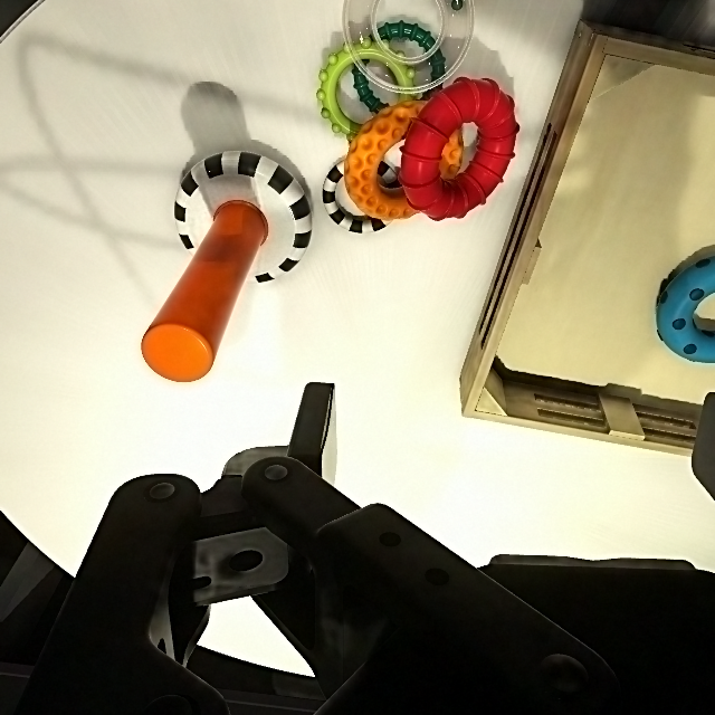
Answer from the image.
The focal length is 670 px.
**Question:** Depth to the orange ring at column 398, row 117, please. (Unit: inches)
**Answer:** roughly 16.9 inches

**Question:** Depth to point column 392, row 612, please. (Unit: inches)
**Answer:** roughly 3.3 inches

**Question:** Depth to the lime green ring at column 345, row 126, please. (Unit: inches)
**Answer:** roughly 18.0 inches

**Question:** Depth to the dark teal ring at column 404, row 30, please. (Unit: inches)
**Answer:** roughly 17.0 inches

**Question:** Depth to the clear ring at column 454, row 34, please. (Unit: inches)
**Answer:** roughly 16.3 inches

**Question:** Depth to the orange post at column 259, row 201, please. (Unit: inches)
**Answer:** roughly 19.4 inches

